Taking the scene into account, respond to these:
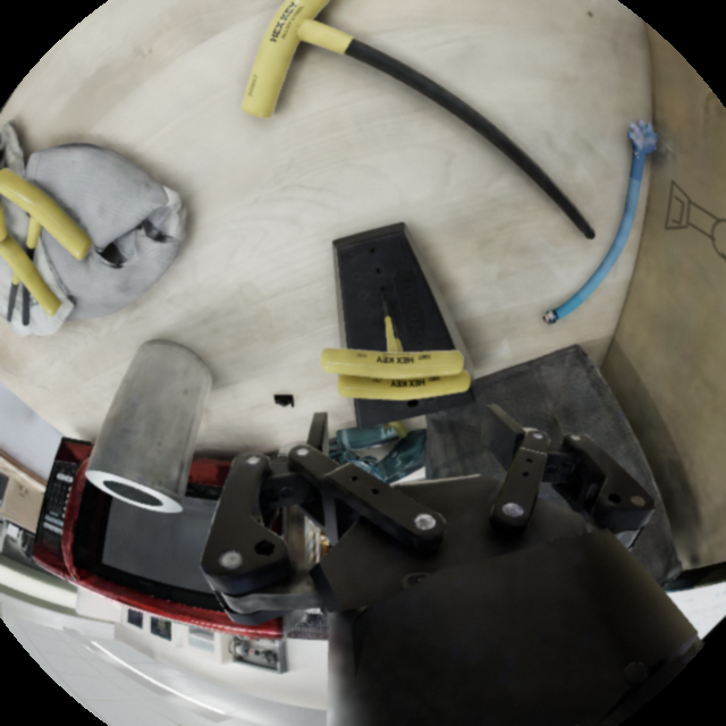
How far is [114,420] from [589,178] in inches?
18.06

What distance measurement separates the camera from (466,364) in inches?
11.88

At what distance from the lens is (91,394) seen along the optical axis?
1.092ft

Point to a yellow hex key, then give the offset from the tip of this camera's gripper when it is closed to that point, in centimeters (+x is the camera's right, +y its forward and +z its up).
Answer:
(36, 288), offset (-31.6, -1.8, 9.6)

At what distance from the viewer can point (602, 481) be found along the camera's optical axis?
0.271 feet

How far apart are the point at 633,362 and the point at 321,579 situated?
411 millimetres

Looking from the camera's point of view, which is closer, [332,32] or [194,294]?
[332,32]

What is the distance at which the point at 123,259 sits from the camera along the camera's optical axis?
0.629 ft

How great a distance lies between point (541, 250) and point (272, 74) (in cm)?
24.9

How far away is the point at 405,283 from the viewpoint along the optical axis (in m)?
0.226

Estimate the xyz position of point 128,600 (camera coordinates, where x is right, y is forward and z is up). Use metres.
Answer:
(-0.329, 0.243, -0.334)

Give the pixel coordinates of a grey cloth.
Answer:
(133,211)

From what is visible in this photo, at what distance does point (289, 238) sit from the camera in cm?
21.5

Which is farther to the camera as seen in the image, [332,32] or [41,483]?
[41,483]

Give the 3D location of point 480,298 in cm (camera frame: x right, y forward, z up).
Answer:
(11.0, 26.9, 6.0)

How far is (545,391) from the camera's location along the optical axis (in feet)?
1.028

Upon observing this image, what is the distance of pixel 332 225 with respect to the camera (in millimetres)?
210

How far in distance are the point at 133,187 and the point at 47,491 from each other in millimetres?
574

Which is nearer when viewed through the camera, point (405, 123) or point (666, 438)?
point (405, 123)

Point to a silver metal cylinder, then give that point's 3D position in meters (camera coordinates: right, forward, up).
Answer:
[168,377], at (-0.186, 0.252, -0.014)
